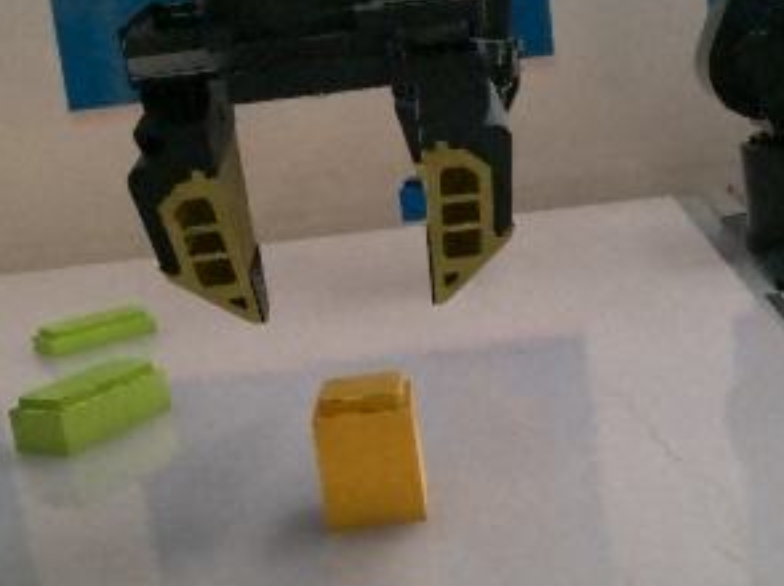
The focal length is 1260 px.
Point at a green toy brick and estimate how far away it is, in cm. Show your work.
Position in the image: (110, 320)
Opposite edges: (34, 345), (151, 316)
Apparent span = sqrt((151 - 34)**2 + (345 - 316)**2) = 121 px
Physical span ~ 6.8 cm
Depth = focal length * physical span / apparent span = 1260 * 6.8 / 121 = 70.8 cm
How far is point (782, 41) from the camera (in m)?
0.671
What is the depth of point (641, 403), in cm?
49.4
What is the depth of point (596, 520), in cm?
38.7
